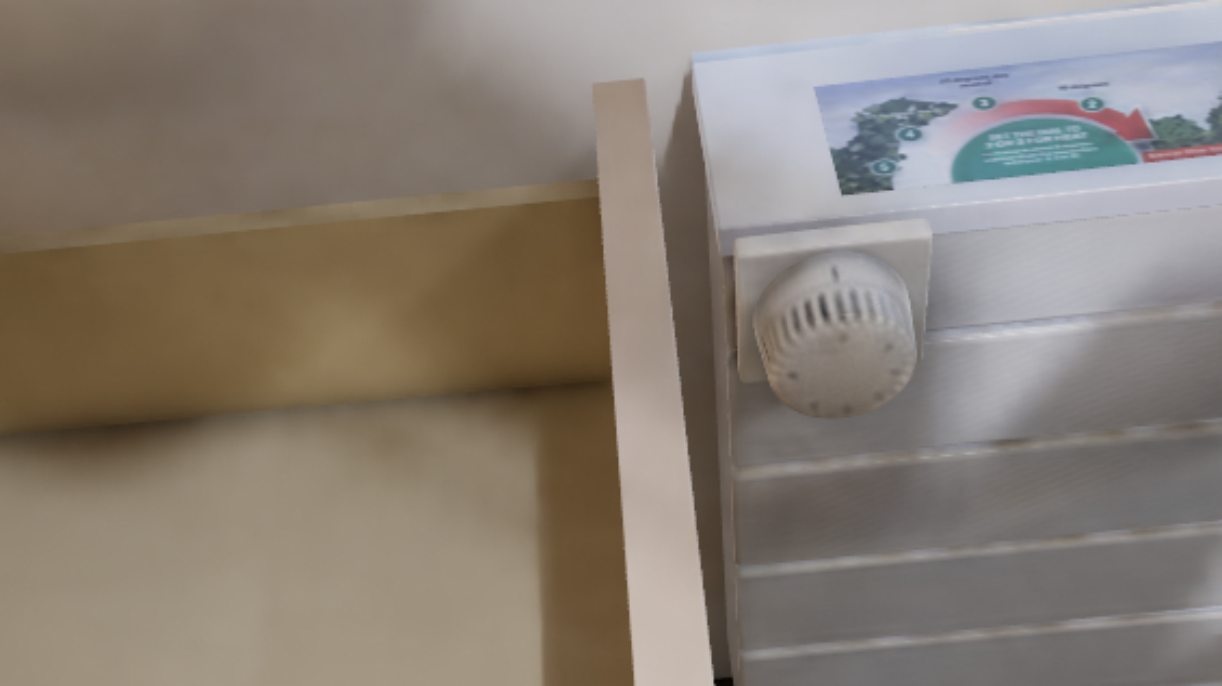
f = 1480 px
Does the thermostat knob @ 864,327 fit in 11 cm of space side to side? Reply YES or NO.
YES.

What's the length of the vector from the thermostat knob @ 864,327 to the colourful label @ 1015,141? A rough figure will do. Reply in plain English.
I get 11 cm.

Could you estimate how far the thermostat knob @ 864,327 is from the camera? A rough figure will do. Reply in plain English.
It's roughly 57 cm from the lens.

